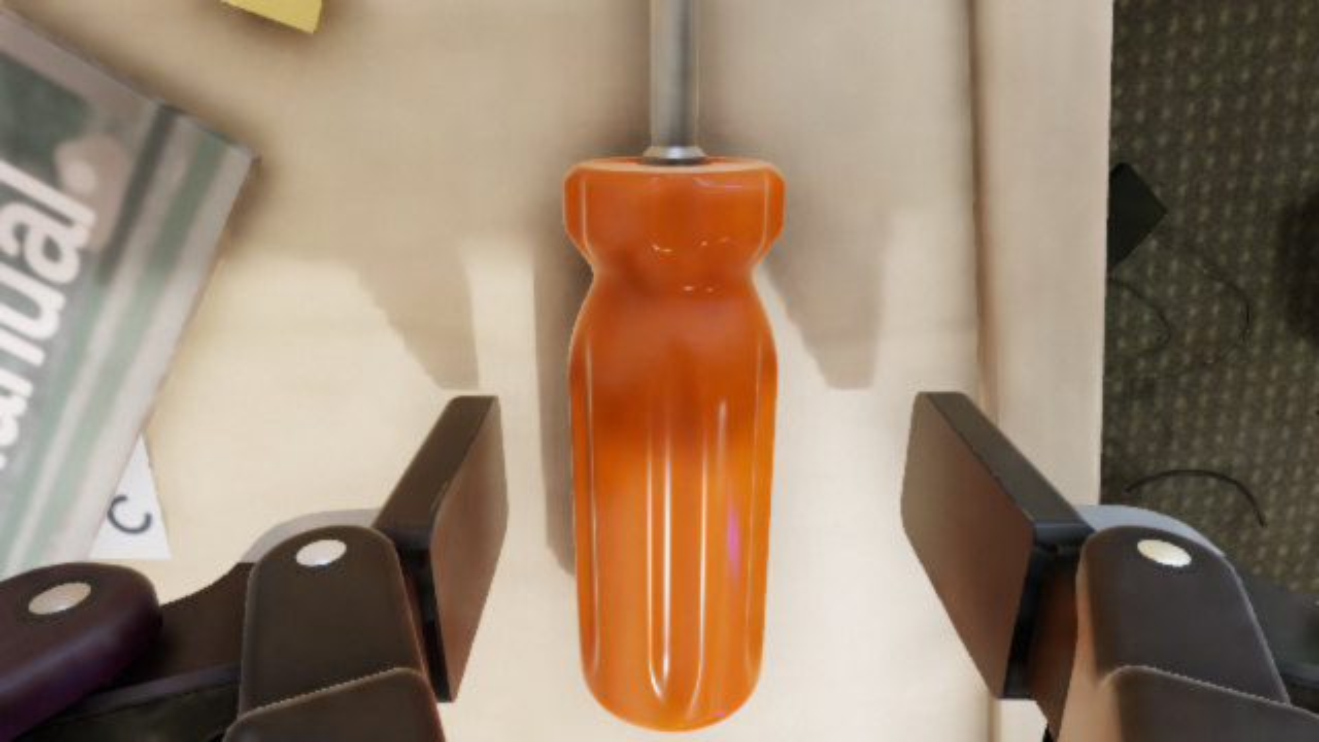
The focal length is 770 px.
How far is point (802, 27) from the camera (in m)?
0.110
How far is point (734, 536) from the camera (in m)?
0.107
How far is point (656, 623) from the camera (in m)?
0.110
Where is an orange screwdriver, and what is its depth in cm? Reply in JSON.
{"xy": [639, 600], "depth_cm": 10.8}
